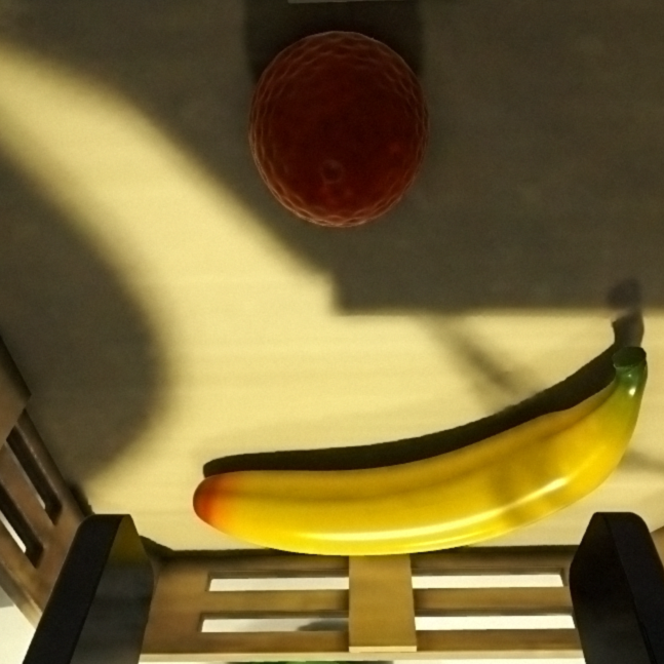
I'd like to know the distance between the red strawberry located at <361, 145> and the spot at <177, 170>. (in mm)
75
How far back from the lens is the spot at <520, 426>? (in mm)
231
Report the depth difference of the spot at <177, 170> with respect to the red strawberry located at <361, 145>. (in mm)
54
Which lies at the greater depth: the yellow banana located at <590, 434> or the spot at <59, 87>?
yellow banana located at <590, 434>
